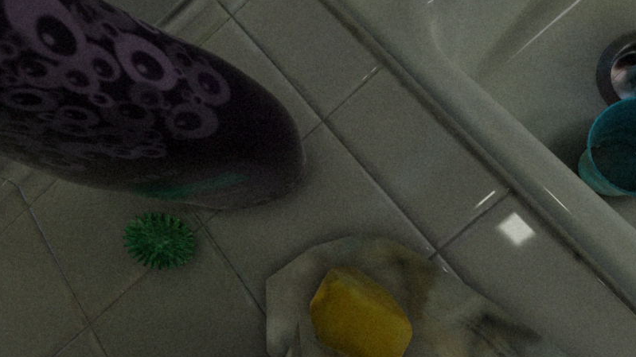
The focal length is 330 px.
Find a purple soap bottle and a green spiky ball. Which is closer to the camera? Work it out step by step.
Purple soap bottle: at (85, 110), depth ≈ 8.6 cm
Green spiky ball: at (173, 242), depth ≈ 20.9 cm
Compare the depths: 8.6 < 20.9
Answer: purple soap bottle
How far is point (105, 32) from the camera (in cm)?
8.2
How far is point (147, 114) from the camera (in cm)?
9.7
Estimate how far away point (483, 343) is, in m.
0.18
